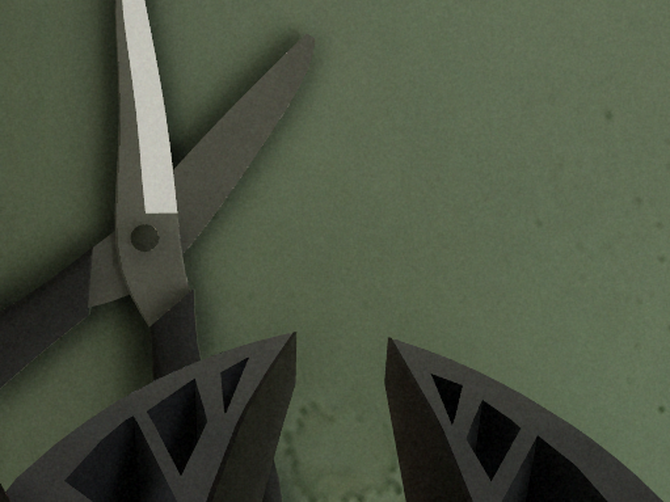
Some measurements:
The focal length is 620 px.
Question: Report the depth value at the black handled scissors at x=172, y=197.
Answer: 18.2 cm

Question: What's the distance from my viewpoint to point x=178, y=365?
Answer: 18.1 cm

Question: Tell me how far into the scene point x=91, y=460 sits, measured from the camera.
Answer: 7.4 cm

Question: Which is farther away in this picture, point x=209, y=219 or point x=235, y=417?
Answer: point x=209, y=219

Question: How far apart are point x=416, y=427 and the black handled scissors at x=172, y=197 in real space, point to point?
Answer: 11.6 cm

